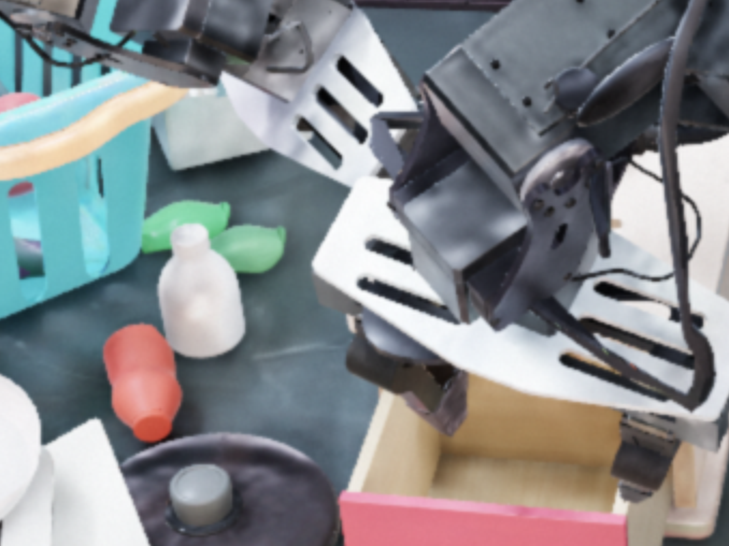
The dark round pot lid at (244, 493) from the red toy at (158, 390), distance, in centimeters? 7.3 cm
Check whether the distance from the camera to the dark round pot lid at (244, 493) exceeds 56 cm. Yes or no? Yes
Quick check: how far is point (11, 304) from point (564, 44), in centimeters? 56.4 cm
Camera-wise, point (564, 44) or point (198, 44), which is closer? Point (564, 44)
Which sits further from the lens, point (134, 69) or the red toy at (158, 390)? The red toy at (158, 390)
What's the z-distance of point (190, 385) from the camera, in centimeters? 126.3 cm
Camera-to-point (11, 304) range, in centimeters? 130.5 cm
